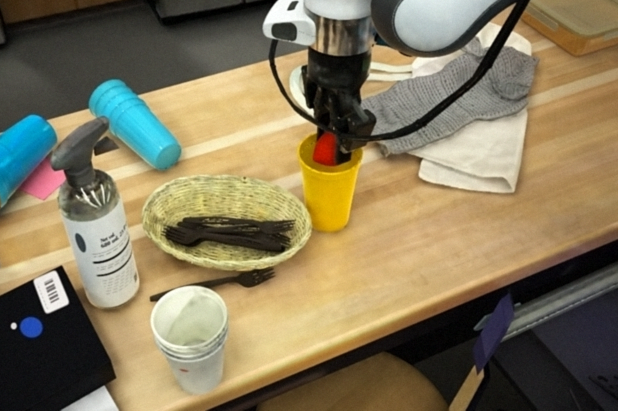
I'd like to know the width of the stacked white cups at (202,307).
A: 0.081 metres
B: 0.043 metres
A: 0.081 metres
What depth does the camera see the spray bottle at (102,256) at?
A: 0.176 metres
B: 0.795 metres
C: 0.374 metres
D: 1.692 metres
B: 0.795 metres
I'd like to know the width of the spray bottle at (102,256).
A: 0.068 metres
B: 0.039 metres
A: 0.068 metres
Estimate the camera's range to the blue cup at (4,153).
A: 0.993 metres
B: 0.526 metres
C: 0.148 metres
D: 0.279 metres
A: 0.993 metres
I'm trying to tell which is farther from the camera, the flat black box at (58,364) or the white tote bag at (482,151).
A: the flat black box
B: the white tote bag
B: the white tote bag
